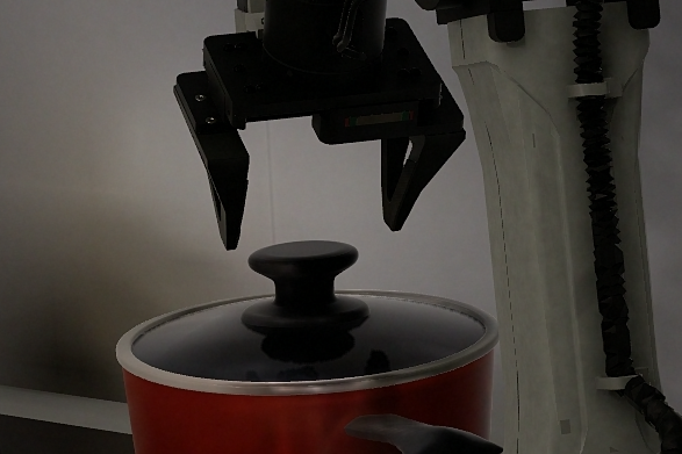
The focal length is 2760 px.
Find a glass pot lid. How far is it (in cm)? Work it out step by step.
Pixel: (383, 325)
Endpoints: (141, 323), (485, 311)
Size in the image = √((485 − 141)² + (323 − 311)²) = 344 px
Physical size ≈ 17.7 cm
Depth = focal length × physical size / size in the image = 2760 × 17.7 / 344 = 142.0 cm
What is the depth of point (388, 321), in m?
1.367
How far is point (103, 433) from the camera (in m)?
1.748
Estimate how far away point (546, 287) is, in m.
0.972
